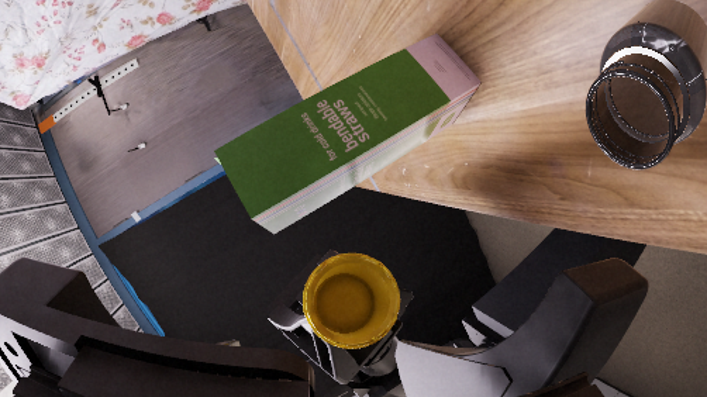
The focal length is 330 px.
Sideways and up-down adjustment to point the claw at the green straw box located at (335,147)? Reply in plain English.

Move 13 mm right and 72 mm up to align with the green straw box located at (335,147).

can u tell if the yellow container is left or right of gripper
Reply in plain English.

Right for the yellow container.

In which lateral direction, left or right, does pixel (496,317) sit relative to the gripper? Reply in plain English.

right

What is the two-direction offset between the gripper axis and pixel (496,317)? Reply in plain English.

In the gripper frame, pointing the fingers straight at pixel (496,317) calls for a shift of 289 mm right and 247 mm down.

